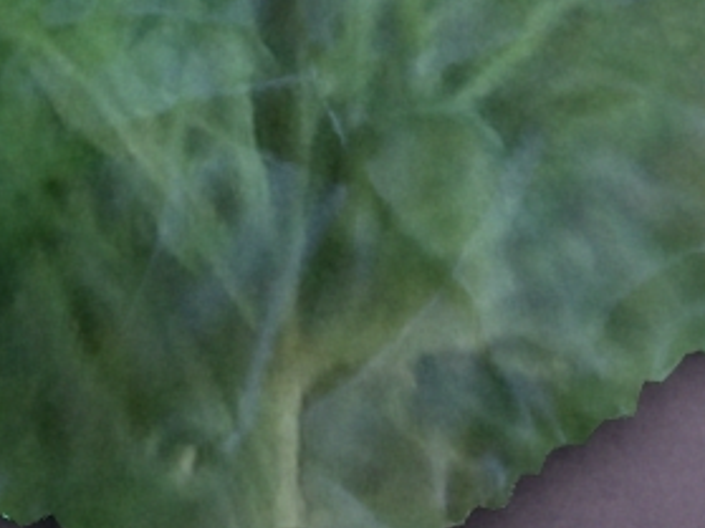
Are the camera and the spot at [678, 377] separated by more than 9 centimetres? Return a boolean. True
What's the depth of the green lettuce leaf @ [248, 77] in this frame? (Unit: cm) 19.5
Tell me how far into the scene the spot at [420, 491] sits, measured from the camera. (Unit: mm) 199
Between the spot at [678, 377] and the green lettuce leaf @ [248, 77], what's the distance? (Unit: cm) 7.0
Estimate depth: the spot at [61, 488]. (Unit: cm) 20.2
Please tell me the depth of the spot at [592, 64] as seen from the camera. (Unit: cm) 20.4
